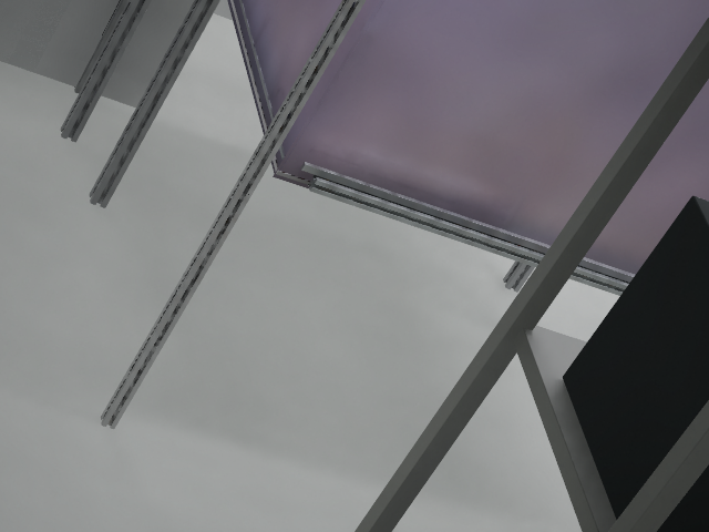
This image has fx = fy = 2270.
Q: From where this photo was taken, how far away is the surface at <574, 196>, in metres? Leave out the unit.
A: 4.58
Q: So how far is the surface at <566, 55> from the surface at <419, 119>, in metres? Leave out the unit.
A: 0.31
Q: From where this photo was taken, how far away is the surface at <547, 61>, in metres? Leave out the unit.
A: 4.36
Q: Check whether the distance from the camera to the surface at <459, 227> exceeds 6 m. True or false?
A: False
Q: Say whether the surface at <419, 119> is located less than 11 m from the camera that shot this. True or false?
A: True
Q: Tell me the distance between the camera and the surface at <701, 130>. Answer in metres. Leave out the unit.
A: 4.53
